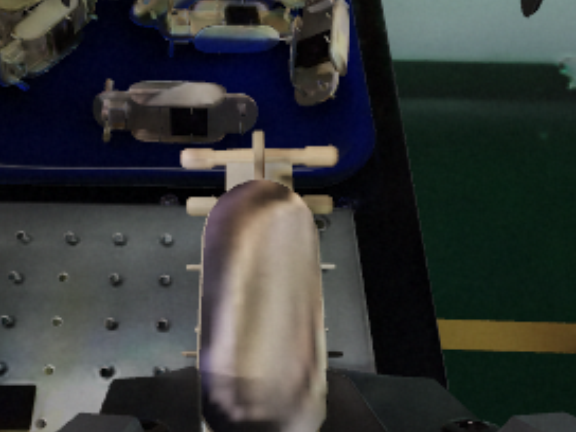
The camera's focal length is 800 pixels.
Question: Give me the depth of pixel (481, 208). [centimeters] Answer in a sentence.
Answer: From the viewpoint of this photo, pixel (481, 208) is 140.6 centimeters away.

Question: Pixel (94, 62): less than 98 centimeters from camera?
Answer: Yes

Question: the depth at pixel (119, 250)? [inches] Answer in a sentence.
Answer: Looking through the camera, pixel (119, 250) is about 15.5 inches away.

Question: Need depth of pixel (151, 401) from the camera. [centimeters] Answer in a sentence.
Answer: Pixel (151, 401) is at a depth of 9.9 centimeters.

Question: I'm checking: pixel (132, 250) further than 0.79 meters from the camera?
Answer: No

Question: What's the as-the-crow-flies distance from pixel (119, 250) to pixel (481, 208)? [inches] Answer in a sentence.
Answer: Measured in 3D, the distance from pixel (119, 250) to pixel (481, 208) is 43.0 inches.

